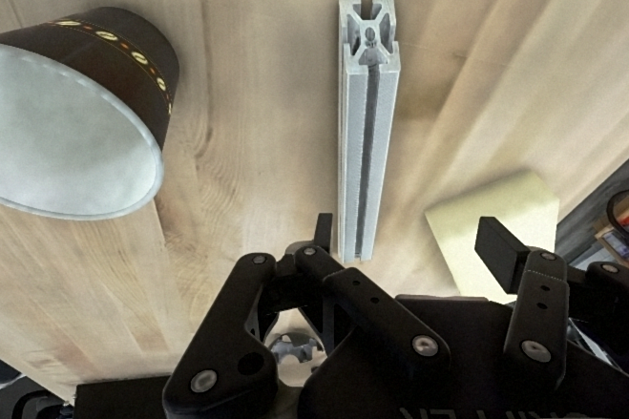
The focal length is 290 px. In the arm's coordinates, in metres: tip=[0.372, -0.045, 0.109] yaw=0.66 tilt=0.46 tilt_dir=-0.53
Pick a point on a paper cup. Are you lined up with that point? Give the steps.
Paper cup: at (58, 91)
Going straight down, the gripper lands at: (364, 128)
Gap right in the image: about -0.194 m
Gap up in the image: about 0.049 m
Image right, in the arm's axes = (cos(yaw), sin(yaw)) = (cos(0.66), sin(0.66)) = (0.790, 0.613)
Image up, in the arm's axes = (-sin(yaw), cos(yaw)) = (-0.613, 0.790)
Move = gap right * image right + gap up * image up = -0.194 * (0.790, 0.613) + 0.049 * (-0.613, 0.790) = (-0.183, -0.080) m
Target = tip + move = (0.372, -0.045) + (-0.183, -0.080) = (0.189, -0.125) m
Length of the move = sqrt((-0.183)^2 + (-0.080)^2) = 0.200 m
Lined up (within 0.02 m)? 0.200 >= 0.02, so no
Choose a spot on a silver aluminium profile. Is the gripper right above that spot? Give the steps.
Silver aluminium profile: at (357, 84)
Going straight down, the gripper lands at: (364, 128)
Gap right in the image: about -0.010 m
Gap up in the image: about 0.044 m
Image right, in the arm's axes = (cos(yaw), sin(yaw)) = (cos(0.66), sin(0.66)) = (0.790, 0.613)
Image up, in the arm's axes = (-sin(yaw), cos(yaw)) = (-0.613, 0.790)
Move = gap right * image right + gap up * image up = -0.010 * (0.790, 0.613) + 0.044 * (-0.613, 0.790) = (-0.035, 0.029) m
Target = tip + move = (0.372, -0.045) + (-0.035, 0.029) = (0.337, -0.016) m
Length of the move = sqrt((-0.035)^2 + 0.029^2) = 0.045 m
Lined up (within 0.02 m)? 0.045 >= 0.02, so no
